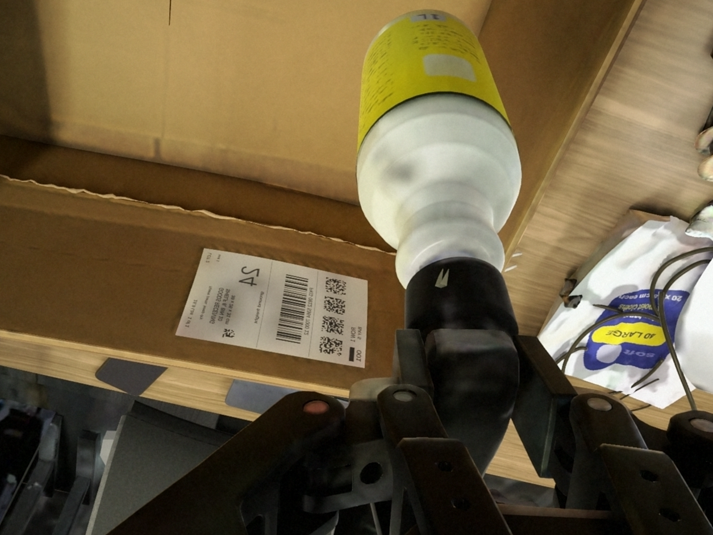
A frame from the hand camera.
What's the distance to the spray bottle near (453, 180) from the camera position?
about 8.1 in
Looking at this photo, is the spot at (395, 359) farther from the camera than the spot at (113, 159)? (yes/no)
no
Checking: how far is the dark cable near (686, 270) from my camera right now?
about 26.0 in
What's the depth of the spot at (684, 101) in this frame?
about 22.1 in
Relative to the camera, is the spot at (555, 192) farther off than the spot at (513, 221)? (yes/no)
yes
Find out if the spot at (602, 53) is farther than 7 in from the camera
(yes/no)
yes
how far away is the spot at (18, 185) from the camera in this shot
about 21.6 in
